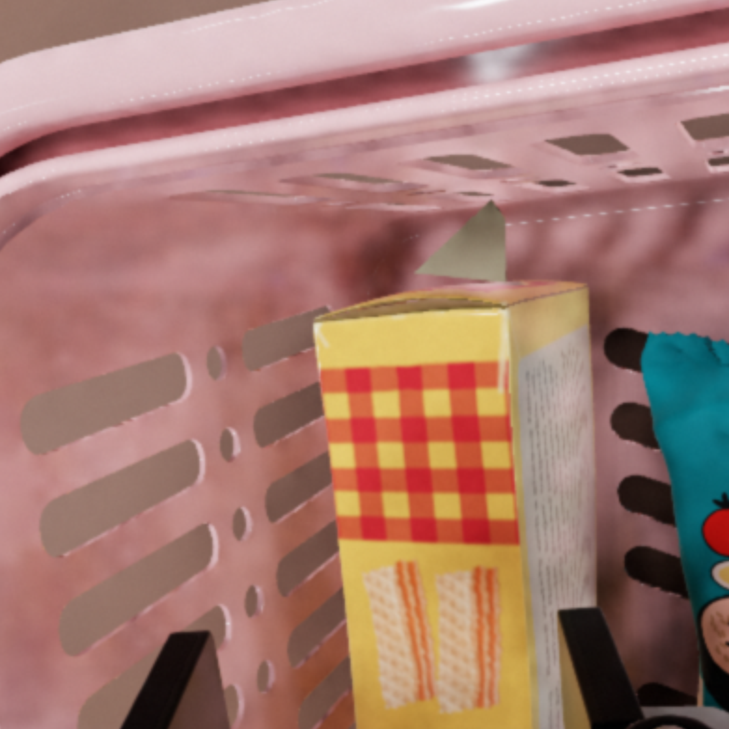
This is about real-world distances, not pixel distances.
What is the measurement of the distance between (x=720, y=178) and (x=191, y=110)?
0.145 m

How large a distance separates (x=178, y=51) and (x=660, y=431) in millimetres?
143

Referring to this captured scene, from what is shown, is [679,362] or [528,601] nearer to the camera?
[528,601]

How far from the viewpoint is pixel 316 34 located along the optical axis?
0.336ft

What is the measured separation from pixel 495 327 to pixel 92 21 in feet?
0.589

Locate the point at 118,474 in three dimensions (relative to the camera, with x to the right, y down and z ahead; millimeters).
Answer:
(-75, 34, 310)

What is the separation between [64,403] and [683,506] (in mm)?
189

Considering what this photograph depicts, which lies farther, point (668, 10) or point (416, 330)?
point (416, 330)

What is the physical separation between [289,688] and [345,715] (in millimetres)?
29

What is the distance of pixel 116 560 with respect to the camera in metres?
0.173

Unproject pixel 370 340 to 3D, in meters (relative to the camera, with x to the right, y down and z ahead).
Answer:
(0.001, -0.004, 0.171)

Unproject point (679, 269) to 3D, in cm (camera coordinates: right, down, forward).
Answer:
(7.4, -2.2, 23.6)

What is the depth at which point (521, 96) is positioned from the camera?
9.7 centimetres

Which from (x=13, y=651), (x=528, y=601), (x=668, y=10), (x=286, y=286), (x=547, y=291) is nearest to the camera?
(x=668, y=10)

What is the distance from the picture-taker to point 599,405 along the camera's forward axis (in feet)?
0.815

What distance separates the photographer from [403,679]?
0.597 feet

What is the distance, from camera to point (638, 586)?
253 millimetres

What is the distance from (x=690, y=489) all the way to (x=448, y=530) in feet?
0.217

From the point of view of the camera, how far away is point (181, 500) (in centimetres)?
19.0

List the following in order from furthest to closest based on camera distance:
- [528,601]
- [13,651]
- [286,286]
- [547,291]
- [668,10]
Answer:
[286,286]
[547,291]
[528,601]
[13,651]
[668,10]

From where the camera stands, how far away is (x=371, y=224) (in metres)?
0.243

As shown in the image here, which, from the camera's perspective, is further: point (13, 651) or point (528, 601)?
point (528, 601)

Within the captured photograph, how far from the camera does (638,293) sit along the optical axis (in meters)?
0.240
